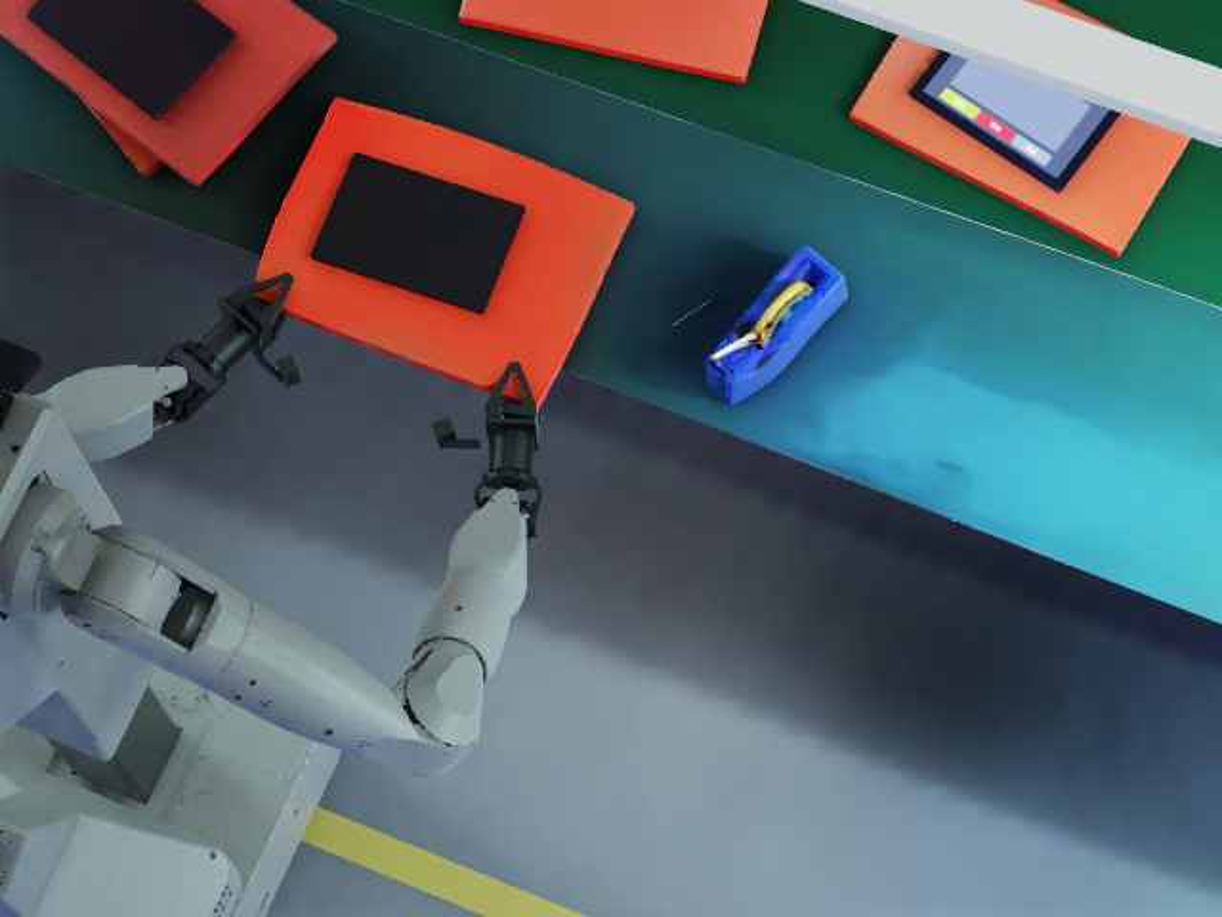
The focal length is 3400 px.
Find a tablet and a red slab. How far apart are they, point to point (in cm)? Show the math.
Tablet: pixel (388, 247), depth ≈ 451.2 cm
Red slab: pixel (585, 232), depth ≈ 452.2 cm
Gap across the image ≈ 26.2 cm
Depth gap = 452.2 - 451.2 = 1.0 cm
Straight-line distance = sqrt(gap across the image^2 + depth gap^2) = sqrt(26.2^2 + 1.0^2) = 26.2 cm
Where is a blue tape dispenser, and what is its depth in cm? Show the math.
Position in the image: (739, 346)
Edges: (716, 394), (830, 265)
Apparent size = sqrt((830 - 716)^2 + (394 - 265)^2) = 172 px
Physical size ≈ 22.4 cm
Distance = focal length * physical size / apparent size = 3400 * 22.4 / 172 = 442.8 cm
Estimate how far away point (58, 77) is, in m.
4.615
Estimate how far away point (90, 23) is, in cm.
461.9
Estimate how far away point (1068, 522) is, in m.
4.390
